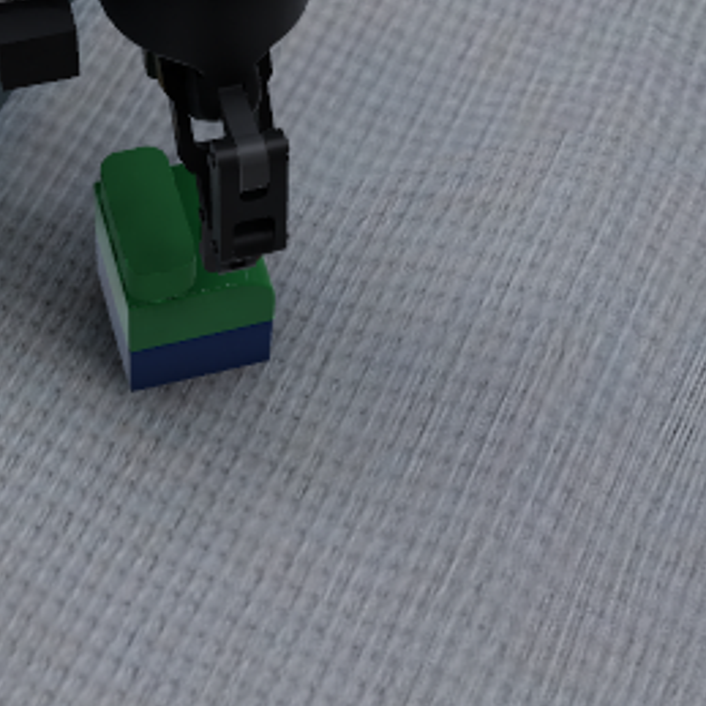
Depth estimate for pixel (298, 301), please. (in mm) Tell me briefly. The z-distance from the camera to pixel (298, 301) is 935 mm.
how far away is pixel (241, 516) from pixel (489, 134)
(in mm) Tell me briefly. As the crow flies, pixel (489, 134) to pixel (241, 516) is 227 mm.
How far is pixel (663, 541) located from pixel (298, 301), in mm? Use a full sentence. A straight line from pixel (663, 541) to pixel (298, 301) would be 190 mm long.
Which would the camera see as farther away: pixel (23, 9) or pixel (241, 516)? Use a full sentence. As for pixel (23, 9) and pixel (241, 516), the farther away is pixel (241, 516).
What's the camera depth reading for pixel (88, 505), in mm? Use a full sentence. From the viewpoint of this photo, pixel (88, 505) is 882 mm away.
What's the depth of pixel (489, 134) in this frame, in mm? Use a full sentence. The distance between the camera and pixel (489, 134) comes out to 985 mm.
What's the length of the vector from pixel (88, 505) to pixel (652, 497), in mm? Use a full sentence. The vector from pixel (88, 505) to pixel (652, 497) has a length of 239 mm.
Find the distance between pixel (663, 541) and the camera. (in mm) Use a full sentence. Seen from the camera, pixel (663, 541) lies at a depth of 896 mm.
